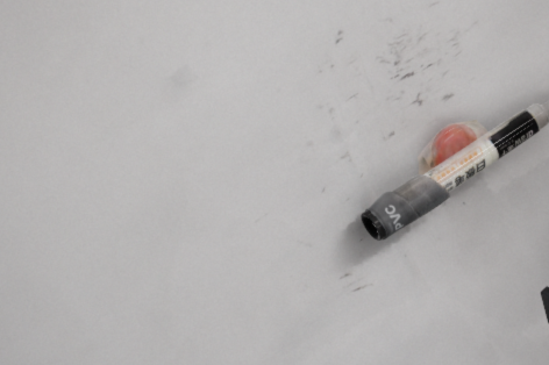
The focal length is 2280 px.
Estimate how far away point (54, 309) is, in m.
1.133
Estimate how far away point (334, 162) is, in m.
1.196
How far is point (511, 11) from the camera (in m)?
1.227
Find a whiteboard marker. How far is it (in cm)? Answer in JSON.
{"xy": [472, 141], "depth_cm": 121.3}
